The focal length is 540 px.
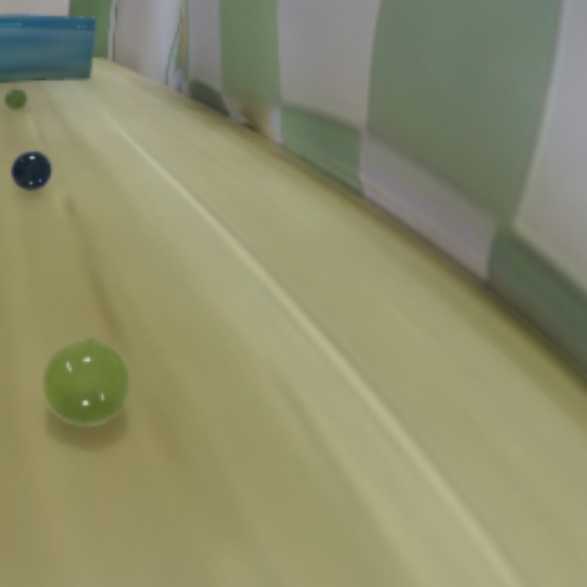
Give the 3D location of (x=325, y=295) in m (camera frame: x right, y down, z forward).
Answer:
(0.009, 0.001, 0.151)

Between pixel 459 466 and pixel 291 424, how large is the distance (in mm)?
36

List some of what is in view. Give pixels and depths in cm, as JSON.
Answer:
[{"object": "green glass bead", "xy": [100, 385], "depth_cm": 7.5}]

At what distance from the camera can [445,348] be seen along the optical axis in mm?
145

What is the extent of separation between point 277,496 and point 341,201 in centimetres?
18.6

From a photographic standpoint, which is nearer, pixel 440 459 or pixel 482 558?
pixel 482 558

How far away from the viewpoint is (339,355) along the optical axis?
0.12m

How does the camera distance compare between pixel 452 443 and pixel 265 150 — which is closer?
pixel 452 443

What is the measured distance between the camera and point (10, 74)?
0.40 meters

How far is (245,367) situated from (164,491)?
39 millimetres

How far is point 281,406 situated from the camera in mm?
101

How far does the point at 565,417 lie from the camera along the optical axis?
0.437ft

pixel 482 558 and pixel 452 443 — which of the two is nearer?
pixel 482 558

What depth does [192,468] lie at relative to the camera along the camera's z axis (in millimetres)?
80

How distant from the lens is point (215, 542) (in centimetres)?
6.9

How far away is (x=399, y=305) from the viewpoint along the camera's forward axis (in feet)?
0.53

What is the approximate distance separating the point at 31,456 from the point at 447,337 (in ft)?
0.39

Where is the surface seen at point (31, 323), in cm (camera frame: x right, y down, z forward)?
(-5.4, 0.5, 10.2)
